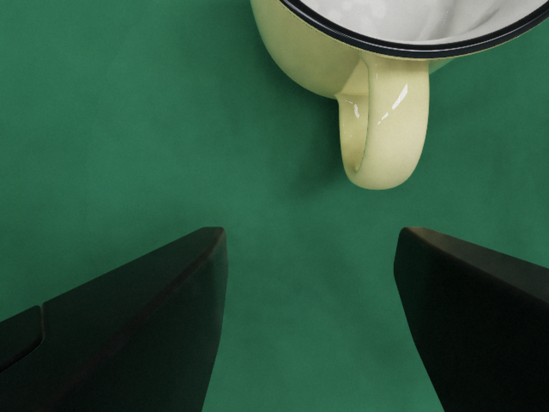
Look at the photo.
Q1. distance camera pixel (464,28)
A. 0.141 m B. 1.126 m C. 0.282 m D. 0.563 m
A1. A.

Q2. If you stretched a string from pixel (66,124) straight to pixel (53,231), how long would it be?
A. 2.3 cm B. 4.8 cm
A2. B.

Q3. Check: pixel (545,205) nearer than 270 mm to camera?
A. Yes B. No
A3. A.

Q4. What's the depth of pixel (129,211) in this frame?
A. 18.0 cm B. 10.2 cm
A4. A.

